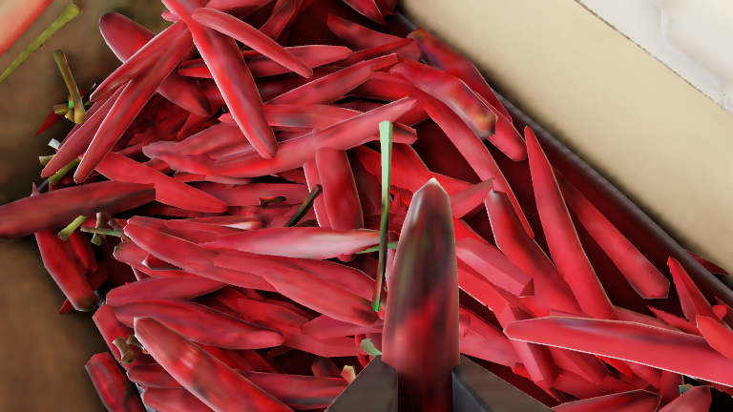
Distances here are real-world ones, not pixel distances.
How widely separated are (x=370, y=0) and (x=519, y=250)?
0.154 metres

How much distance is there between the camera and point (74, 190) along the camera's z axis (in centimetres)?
26.8

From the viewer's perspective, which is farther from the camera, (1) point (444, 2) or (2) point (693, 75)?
(1) point (444, 2)

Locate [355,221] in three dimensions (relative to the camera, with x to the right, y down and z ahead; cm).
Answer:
(-0.5, 0.7, 20.7)

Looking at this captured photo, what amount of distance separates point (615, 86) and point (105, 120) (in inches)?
8.92

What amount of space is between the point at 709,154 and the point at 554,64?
0.061 metres

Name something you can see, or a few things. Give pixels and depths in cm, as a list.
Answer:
- chili (424, 270): 9.5 cm

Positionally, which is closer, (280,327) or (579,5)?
(579,5)

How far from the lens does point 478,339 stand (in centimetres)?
19.4

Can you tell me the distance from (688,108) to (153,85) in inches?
8.85

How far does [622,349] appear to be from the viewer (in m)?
0.138

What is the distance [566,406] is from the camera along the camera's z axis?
16.7 cm

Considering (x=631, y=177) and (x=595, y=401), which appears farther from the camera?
(x=631, y=177)

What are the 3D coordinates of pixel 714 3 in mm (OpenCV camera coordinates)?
(85, -50, 112)

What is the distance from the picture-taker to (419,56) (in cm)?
25.0

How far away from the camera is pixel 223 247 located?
0.718ft

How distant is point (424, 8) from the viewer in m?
0.237

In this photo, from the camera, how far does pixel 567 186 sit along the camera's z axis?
0.662 ft
